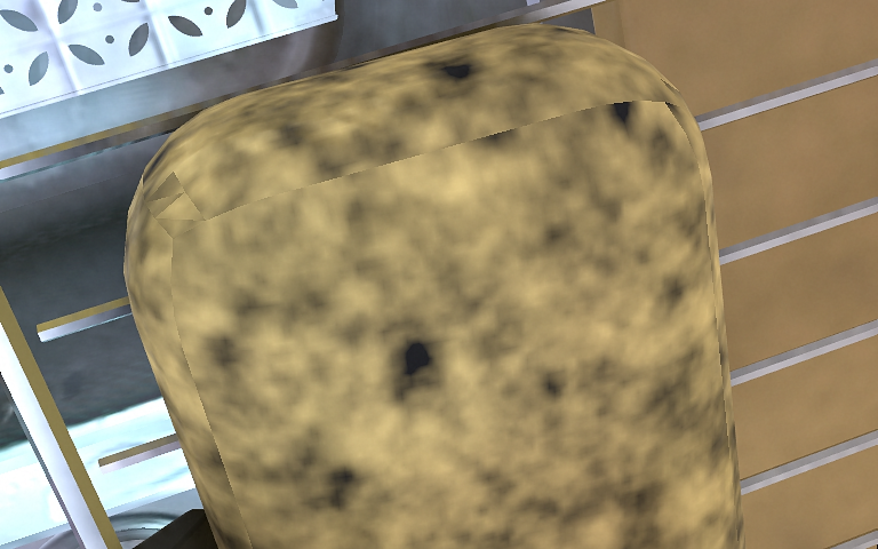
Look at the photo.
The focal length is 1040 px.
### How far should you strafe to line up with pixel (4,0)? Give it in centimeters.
Left by 19.5 centimeters

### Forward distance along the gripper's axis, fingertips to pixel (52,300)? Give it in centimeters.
20.8 centimeters

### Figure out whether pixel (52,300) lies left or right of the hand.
Left

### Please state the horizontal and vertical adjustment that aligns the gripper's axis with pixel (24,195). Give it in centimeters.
Left by 19.8 centimeters, down by 8.4 centimeters

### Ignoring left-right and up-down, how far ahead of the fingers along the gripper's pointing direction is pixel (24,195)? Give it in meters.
0.278 meters

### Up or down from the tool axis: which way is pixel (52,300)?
Down

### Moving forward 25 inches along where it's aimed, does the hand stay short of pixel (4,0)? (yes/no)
No

